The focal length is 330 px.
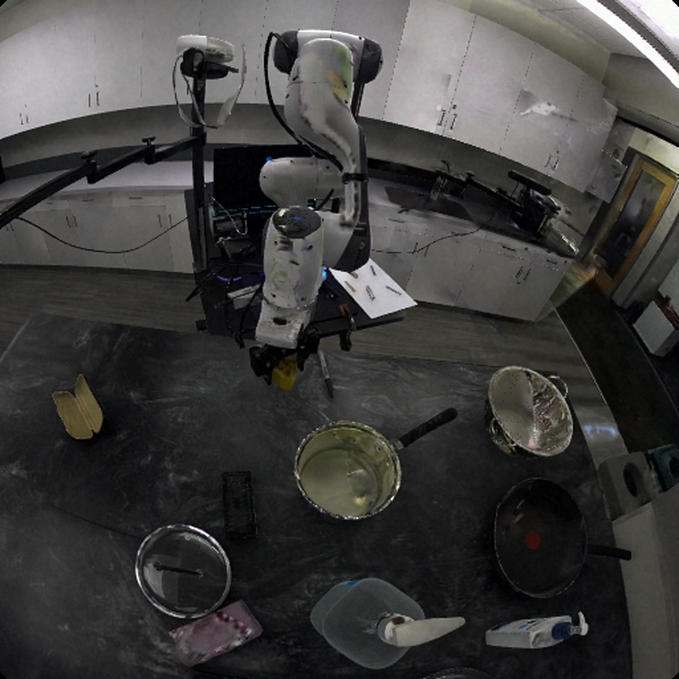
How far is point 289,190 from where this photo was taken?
0.71m

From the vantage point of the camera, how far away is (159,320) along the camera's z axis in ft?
7.08

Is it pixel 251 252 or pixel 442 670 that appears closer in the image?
pixel 442 670

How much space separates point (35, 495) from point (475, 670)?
89.1 cm

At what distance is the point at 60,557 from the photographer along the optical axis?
342 millimetres

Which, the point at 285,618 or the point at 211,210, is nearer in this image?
the point at 285,618

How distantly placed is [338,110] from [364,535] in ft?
2.35

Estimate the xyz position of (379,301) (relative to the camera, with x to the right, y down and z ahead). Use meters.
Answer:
(0.131, -0.122, 1.050)

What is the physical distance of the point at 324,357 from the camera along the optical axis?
790 mm

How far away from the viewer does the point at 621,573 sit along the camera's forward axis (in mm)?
446

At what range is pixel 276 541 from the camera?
1.580 ft

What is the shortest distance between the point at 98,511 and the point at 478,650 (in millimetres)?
739

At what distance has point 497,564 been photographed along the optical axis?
0.46 m

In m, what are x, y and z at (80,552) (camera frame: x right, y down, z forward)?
(-0.464, 0.381, 0.365)

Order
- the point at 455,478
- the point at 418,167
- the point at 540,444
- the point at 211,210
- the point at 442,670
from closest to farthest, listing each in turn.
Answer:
the point at 442,670
the point at 455,478
the point at 540,444
the point at 418,167
the point at 211,210

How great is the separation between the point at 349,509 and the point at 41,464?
646 millimetres

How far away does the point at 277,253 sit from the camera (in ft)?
1.40
